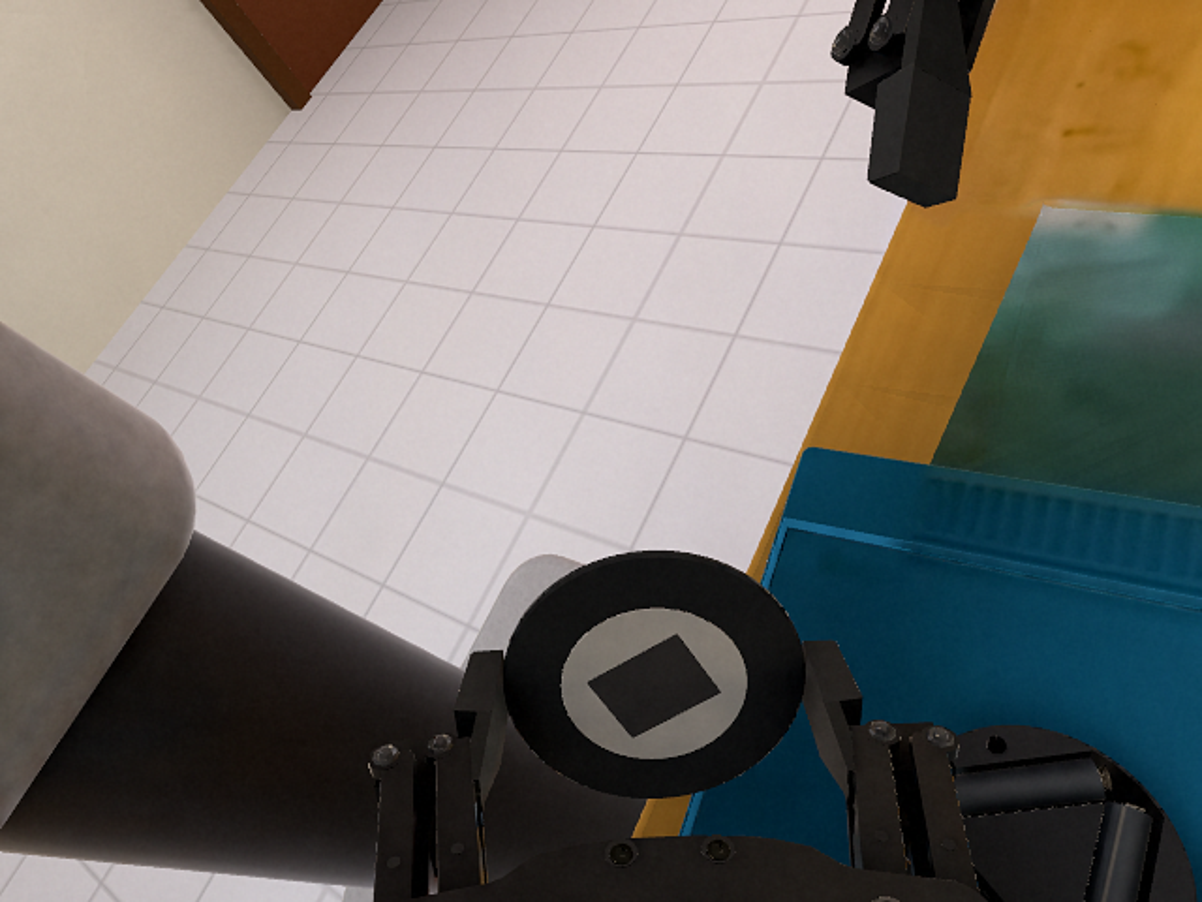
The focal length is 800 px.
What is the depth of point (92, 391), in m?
0.24
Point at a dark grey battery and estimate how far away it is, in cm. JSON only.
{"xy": [1032, 793], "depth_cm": 20.7}
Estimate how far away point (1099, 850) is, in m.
0.20
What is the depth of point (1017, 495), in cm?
26.9
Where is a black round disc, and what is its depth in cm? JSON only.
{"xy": [682, 630], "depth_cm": 17.0}
